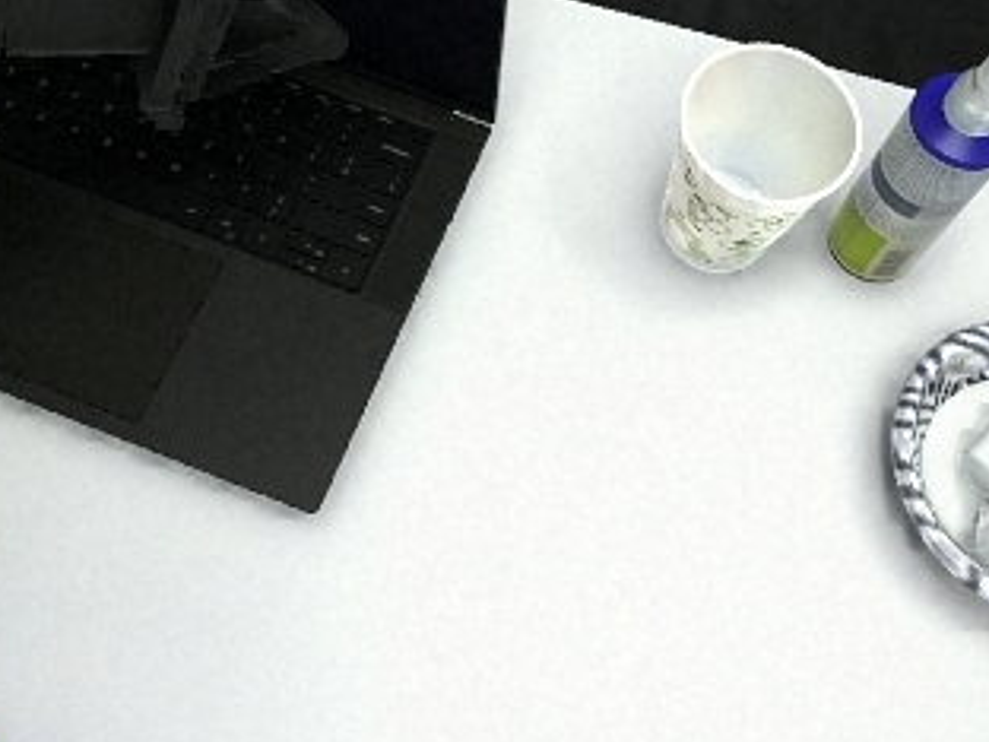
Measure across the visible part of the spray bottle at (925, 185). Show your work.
True size ≈ 4.9 cm
Edges: (878, 150), (960, 211)
Apparent size = √((960 − 878)² + (211 − 150)²) = 102 px
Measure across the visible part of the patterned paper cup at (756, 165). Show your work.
True size ≈ 8.1 cm
Edges: (683, 92), (804, 213)
Apparent size = √((804 − 683)² + (213 − 92)²) = 171 px
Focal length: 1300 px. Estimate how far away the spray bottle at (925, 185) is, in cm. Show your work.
Distance from the camera = focal length × true size / apparent size = 1300 × 4.9 / 102 = 62.5 cm
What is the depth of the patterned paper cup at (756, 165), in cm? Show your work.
Distance from the camera = focal length × true size / apparent size = 1300 × 8.1 / 171 = 61.6 cm
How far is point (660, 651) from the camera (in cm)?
60.8
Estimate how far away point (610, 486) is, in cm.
64.1
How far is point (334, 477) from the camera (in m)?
0.628
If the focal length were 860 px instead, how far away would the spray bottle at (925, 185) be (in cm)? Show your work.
Distance from the camera = focal length × true size / apparent size = 860 × 4.9 / 102 = 41.3 cm
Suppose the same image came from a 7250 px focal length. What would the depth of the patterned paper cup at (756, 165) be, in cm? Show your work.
Distance from the camera = focal length × true size / apparent size = 7250 × 8.1 / 171 = 343.4 cm
